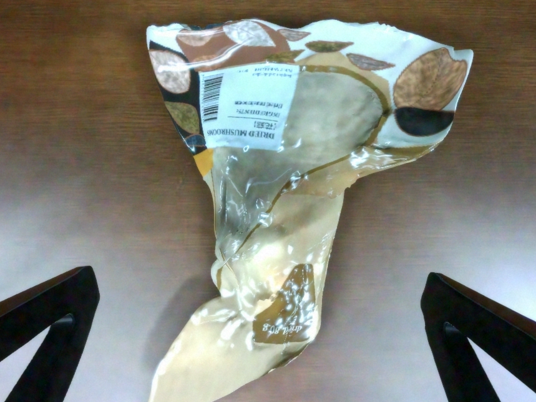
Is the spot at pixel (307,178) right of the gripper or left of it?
right
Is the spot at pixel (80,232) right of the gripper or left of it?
left
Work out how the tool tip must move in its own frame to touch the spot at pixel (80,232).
left 10.8 cm, down 2.1 cm, forward 6.5 cm
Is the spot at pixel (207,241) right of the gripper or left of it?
left
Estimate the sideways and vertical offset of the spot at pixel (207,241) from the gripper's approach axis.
left 3.7 cm, down 2.6 cm
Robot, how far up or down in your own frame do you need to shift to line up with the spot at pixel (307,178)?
up 2.3 cm
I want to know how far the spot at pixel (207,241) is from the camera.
roughly 16.6 cm
